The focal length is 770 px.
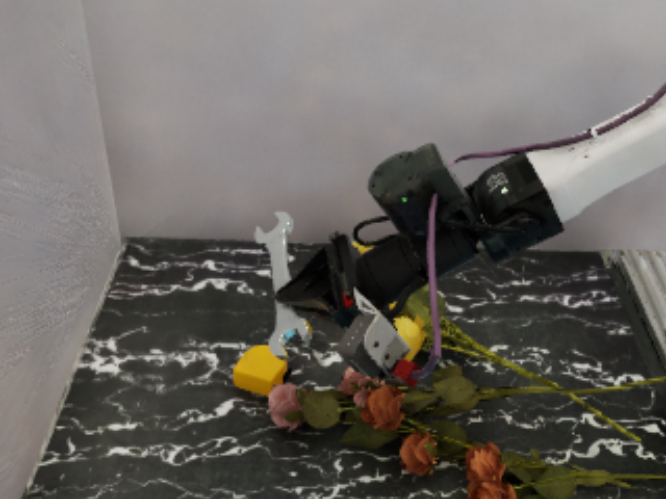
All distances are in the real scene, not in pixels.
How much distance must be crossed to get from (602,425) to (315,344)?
0.37 m

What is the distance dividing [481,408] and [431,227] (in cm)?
34.7

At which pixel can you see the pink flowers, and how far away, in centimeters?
(321, 406), 87.7 centimeters

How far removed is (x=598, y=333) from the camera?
3.341ft

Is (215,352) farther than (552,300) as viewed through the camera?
No

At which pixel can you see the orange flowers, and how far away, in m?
(488, 468), 0.786 m

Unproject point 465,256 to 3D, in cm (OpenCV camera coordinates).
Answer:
(12.5, 0.7, 72.0)

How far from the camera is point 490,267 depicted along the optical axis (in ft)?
3.71

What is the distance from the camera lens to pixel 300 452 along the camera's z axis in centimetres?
86.6

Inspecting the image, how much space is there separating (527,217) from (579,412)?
343mm

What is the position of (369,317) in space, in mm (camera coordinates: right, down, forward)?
(33, 59, 685)

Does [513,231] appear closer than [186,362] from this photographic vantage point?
Yes

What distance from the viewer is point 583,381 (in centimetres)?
94.9

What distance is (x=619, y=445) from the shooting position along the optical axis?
86.8 cm

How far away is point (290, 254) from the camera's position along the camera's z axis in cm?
114.4

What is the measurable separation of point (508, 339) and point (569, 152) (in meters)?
0.38

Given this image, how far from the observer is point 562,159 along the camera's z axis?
68.9 centimetres

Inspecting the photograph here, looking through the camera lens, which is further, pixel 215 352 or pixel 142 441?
pixel 215 352

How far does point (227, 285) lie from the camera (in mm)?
1087

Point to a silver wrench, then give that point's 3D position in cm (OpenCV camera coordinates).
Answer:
(282, 231), at (-5.6, -2.0, 89.6)
